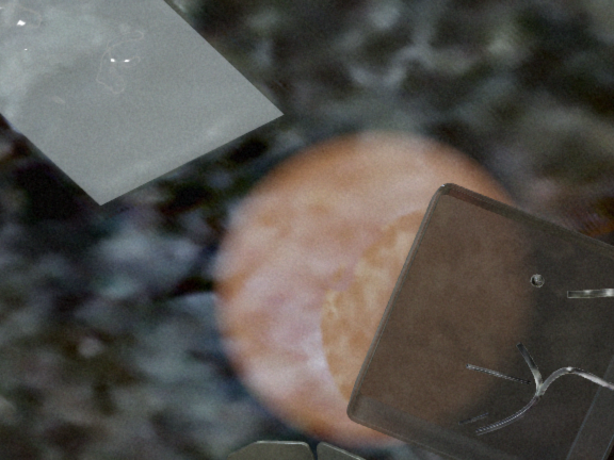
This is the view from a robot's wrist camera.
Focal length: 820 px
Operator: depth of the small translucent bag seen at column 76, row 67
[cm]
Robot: Roughly 18.5 centimeters
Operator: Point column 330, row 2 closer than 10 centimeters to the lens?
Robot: No
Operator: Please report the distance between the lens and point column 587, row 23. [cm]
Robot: Roughly 19.1 centimeters
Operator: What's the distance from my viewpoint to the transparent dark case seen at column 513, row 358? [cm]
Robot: Roughly 20.3 centimeters
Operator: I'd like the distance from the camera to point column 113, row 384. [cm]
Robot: Roughly 20.2 centimeters
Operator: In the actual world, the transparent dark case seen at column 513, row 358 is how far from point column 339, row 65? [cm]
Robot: Roughly 8.3 centimeters
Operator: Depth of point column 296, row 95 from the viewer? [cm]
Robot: Roughly 19.2 centimeters
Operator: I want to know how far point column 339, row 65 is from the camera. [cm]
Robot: Roughly 19.1 centimeters
